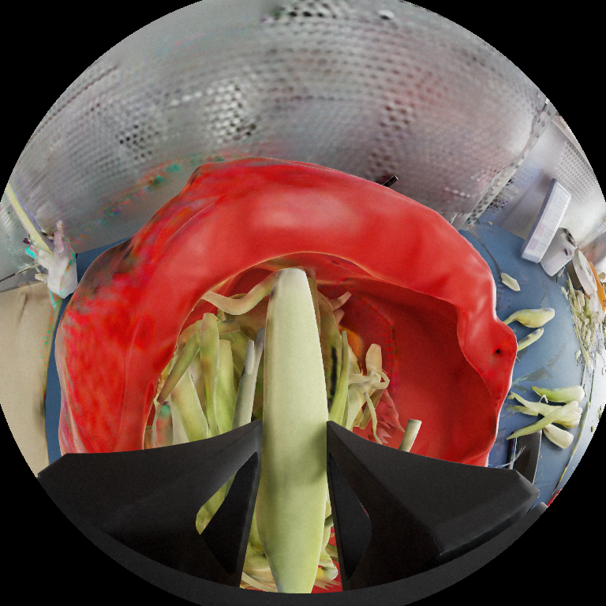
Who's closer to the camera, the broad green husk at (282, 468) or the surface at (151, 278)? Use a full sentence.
Of the surface at (151, 278) and the broad green husk at (282, 468), the one nearer the lens is the broad green husk at (282, 468).
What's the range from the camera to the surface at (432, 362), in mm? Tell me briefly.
The depth at the surface at (432, 362) is 194 mm.
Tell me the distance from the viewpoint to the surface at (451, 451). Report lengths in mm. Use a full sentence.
The photo places the surface at (451, 451) at a depth of 147 mm.
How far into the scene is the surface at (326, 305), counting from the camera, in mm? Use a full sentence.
From the lens, the surface at (326, 305) is about 176 mm away.
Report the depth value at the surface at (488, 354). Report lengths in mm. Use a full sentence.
Seen from the camera, the surface at (488, 354) lies at a depth of 135 mm.
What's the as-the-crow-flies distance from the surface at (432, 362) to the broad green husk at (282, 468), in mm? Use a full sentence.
The surface at (432, 362) and the broad green husk at (282, 468) are 189 mm apart.
